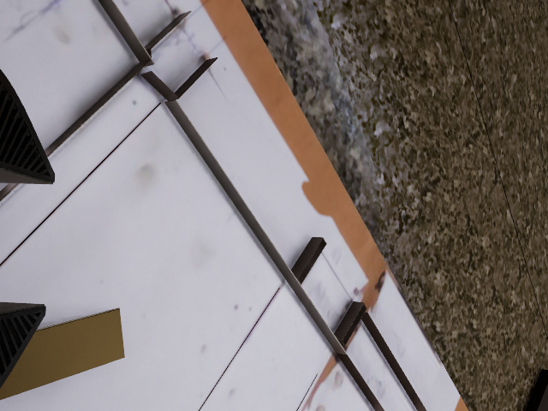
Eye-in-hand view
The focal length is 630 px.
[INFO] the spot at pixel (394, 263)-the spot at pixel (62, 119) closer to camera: spot at pixel (62, 119)
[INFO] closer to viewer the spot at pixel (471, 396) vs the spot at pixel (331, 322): spot at pixel (331, 322)
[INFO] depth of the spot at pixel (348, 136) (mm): 455
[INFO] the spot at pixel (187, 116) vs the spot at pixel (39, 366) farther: spot at pixel (187, 116)
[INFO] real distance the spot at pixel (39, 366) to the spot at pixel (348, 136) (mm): 272
